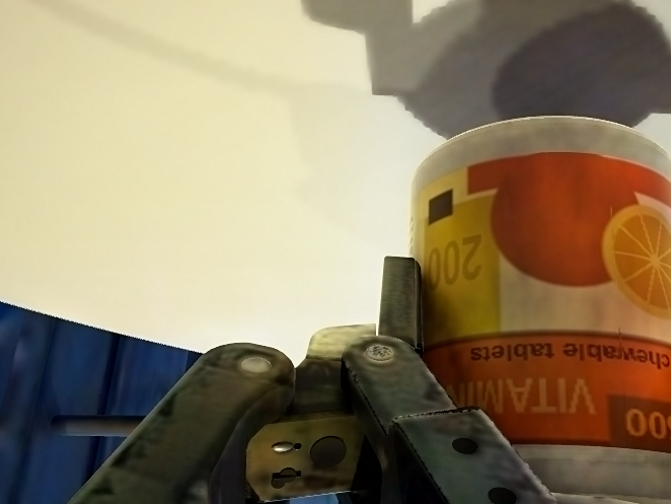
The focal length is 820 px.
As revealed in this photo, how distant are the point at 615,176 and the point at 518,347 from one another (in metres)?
0.037

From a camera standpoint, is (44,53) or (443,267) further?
(44,53)

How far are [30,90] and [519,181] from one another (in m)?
0.122

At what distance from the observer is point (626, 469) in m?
0.128

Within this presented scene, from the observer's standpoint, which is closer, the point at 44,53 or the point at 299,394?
the point at 299,394

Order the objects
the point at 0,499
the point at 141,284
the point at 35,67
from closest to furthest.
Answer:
the point at 35,67 < the point at 141,284 < the point at 0,499

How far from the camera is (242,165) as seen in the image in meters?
0.226

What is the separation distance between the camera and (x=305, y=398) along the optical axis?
120mm

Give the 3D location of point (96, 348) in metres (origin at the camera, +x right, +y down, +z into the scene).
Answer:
(-0.413, 0.167, 1.421)

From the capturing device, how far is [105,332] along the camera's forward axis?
145.1 centimetres

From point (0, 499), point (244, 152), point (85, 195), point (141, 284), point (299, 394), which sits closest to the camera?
point (299, 394)

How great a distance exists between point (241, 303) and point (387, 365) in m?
0.220

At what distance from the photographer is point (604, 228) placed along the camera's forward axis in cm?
14.3

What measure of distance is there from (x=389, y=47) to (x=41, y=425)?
4.014 ft

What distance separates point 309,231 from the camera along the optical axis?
10.35 inches

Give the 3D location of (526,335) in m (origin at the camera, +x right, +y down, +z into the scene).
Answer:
(0.032, 0.014, 0.137)

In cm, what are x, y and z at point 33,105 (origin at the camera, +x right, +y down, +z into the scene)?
(-7.6, -3.7, 20.7)

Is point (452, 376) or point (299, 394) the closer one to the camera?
point (299, 394)

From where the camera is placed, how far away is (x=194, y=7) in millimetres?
166

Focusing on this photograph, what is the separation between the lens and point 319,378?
125 mm

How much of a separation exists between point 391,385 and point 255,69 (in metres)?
0.095

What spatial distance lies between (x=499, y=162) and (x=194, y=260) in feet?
0.545

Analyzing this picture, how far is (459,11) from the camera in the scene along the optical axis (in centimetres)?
16.0
